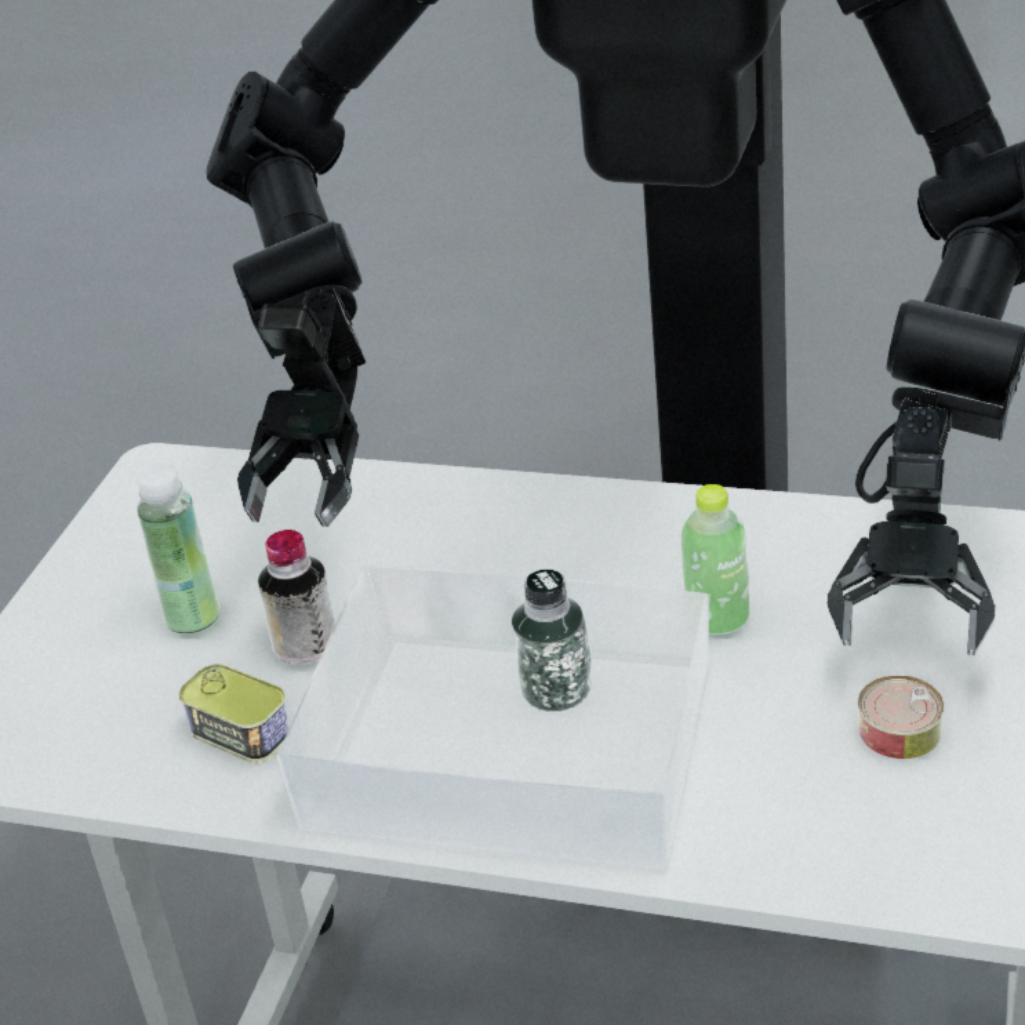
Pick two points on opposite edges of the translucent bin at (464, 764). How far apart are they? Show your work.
Actual span ≈ 35.1 cm
Edge pixels: (305, 691), (693, 734)
Span in the image = √((693 − 305)² + (734 − 691)²) = 390 px
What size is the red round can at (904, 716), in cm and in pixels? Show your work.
Actual span ≈ 7.4 cm
Edge pixels: (858, 716), (943, 716)
Span in the image = 943 − 858 = 85 px
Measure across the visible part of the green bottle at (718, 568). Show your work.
Actual span ≈ 6.1 cm
Edge pixels: (683, 572), (747, 566)
Span in the image = √((747 − 683)² + (572 − 566)²) = 64 px
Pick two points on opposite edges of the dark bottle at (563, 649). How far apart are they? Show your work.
Actual span ≈ 6.8 cm
Edge pixels: (517, 658), (590, 645)
Span in the image = √((590 − 517)² + (658 − 645)²) = 74 px
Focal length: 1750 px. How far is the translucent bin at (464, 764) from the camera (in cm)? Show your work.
Depth = focal length × actual span ÷ span in the image = 1750 × 35.1 ÷ 390 = 157.5 cm
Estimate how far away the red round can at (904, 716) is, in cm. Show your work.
Depth = focal length × actual span ÷ span in the image = 1750 × 7.4 ÷ 85 = 152.4 cm
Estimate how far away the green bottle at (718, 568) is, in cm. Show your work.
Depth = focal length × actual span ÷ span in the image = 1750 × 6.1 ÷ 64 = 166.8 cm
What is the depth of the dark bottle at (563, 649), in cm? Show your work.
Depth = focal length × actual span ÷ span in the image = 1750 × 6.8 ÷ 74 = 160.8 cm
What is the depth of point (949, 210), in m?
1.813
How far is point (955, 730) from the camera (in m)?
1.569
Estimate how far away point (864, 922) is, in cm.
140.0
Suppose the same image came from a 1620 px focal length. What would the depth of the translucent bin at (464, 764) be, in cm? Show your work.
Depth = focal length × actual span ÷ span in the image = 1620 × 35.1 ÷ 390 = 145.8 cm
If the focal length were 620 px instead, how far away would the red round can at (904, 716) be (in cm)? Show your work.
Depth = focal length × actual span ÷ span in the image = 620 × 7.4 ÷ 85 = 54.0 cm
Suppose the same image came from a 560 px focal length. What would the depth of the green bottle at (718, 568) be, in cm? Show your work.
Depth = focal length × actual span ÷ span in the image = 560 × 6.1 ÷ 64 = 53.4 cm
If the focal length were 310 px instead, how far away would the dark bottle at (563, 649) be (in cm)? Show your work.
Depth = focal length × actual span ÷ span in the image = 310 × 6.8 ÷ 74 = 28.5 cm
